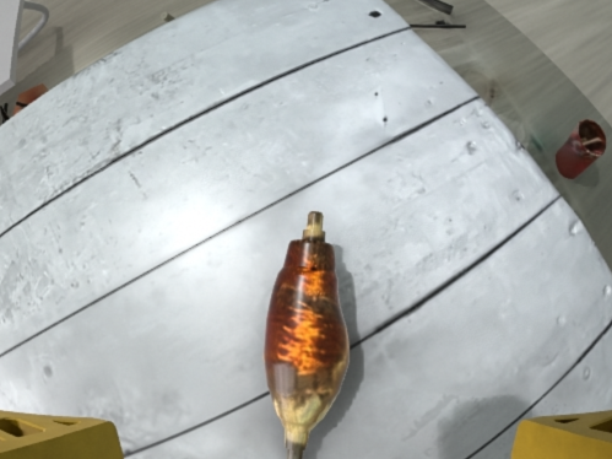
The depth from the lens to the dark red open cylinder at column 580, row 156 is 18 inches.
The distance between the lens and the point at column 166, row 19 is 17 inches.
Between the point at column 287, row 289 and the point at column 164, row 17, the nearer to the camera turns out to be the point at column 287, row 289.
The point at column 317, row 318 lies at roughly 6 inches from the camera.
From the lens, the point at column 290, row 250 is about 7 inches away.
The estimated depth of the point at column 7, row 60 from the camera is 16 inches.
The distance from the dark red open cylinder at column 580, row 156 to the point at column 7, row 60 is 36 inches.
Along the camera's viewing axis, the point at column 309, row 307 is 7 inches out.
